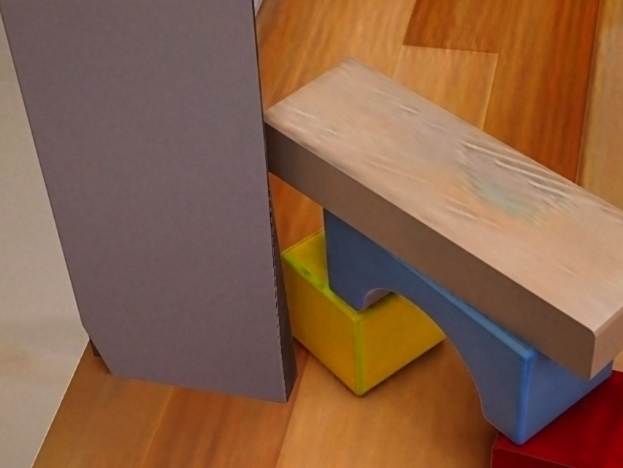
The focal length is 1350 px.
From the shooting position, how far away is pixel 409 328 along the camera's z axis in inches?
12.69

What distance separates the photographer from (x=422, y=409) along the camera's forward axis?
32.3 centimetres

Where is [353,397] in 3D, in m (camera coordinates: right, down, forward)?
(0.010, 0.039, 0.327)

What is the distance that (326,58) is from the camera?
1.388 feet

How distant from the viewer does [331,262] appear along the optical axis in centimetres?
30.3

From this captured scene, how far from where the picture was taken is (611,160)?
382mm

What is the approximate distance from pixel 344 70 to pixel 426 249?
5.2 centimetres

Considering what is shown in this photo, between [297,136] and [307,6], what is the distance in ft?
0.56

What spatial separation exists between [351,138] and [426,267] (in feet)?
0.11

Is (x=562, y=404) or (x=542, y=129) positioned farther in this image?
(x=542, y=129)

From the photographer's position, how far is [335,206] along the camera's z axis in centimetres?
28.4

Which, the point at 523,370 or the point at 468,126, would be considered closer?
the point at 523,370

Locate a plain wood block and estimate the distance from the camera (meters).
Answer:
[413, 183], 0.271 meters

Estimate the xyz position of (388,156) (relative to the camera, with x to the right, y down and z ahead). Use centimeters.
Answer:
(1.6, -1.6, 27.7)

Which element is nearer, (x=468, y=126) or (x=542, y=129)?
(x=468, y=126)

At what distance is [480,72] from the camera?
0.41m

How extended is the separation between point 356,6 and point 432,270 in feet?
0.63

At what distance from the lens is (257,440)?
0.32 meters
